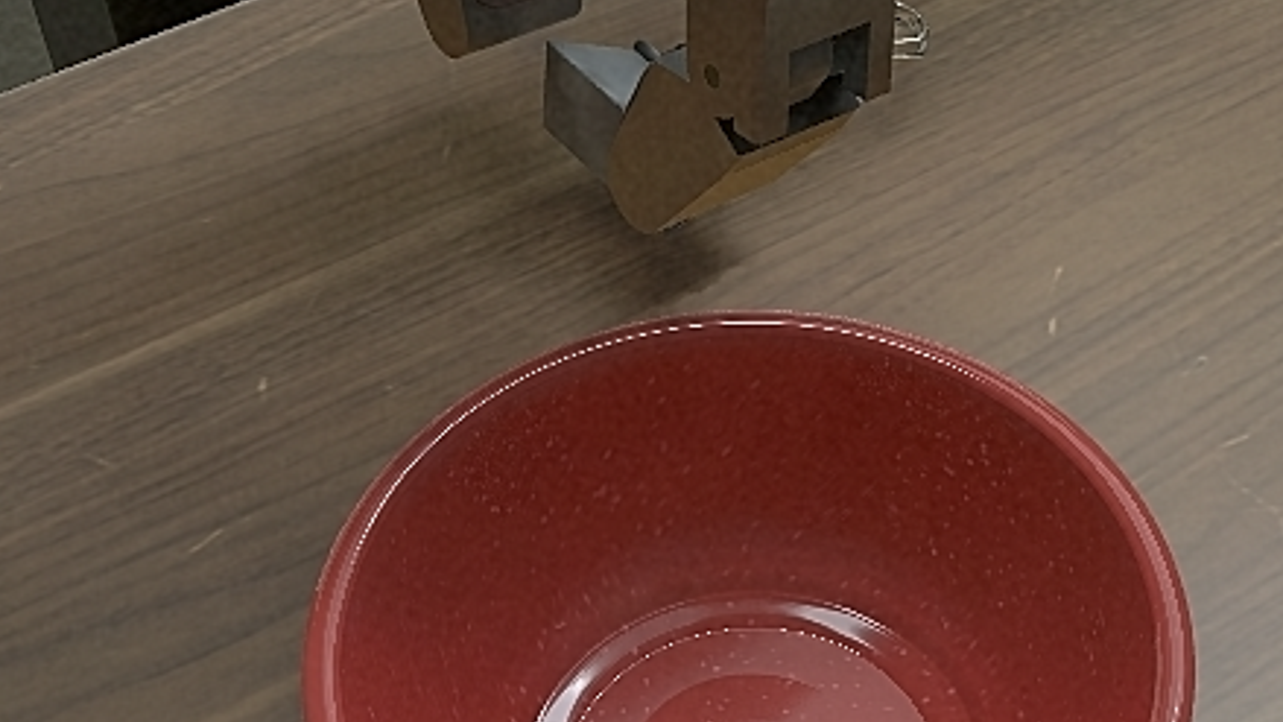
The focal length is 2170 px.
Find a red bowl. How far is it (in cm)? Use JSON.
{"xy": [881, 580], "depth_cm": 45.9}
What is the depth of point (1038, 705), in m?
0.430
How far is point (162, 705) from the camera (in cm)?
45.0
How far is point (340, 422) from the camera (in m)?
0.500
